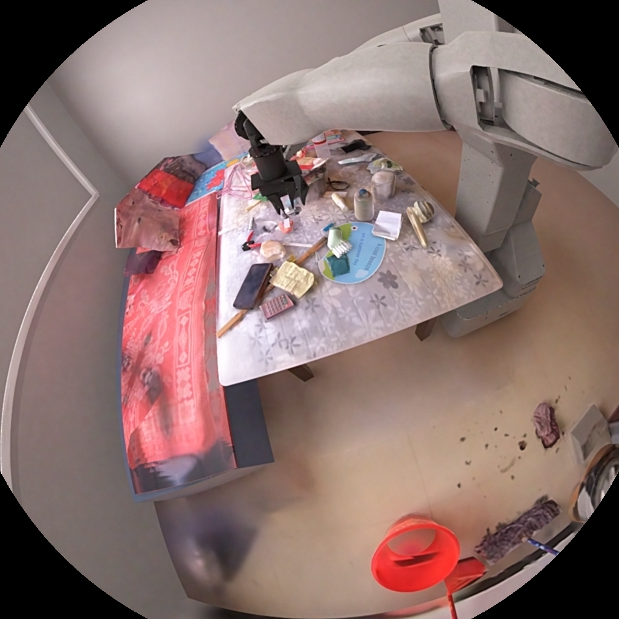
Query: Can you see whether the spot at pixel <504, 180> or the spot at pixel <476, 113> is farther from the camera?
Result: the spot at pixel <504, 180>
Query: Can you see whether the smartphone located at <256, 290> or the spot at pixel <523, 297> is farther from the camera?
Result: the spot at pixel <523, 297>
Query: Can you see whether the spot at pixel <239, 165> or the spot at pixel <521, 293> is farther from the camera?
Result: the spot at pixel <239, 165>
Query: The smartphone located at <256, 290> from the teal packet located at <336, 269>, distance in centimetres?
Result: 23.2 cm
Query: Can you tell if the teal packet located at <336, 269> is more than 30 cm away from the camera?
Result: yep
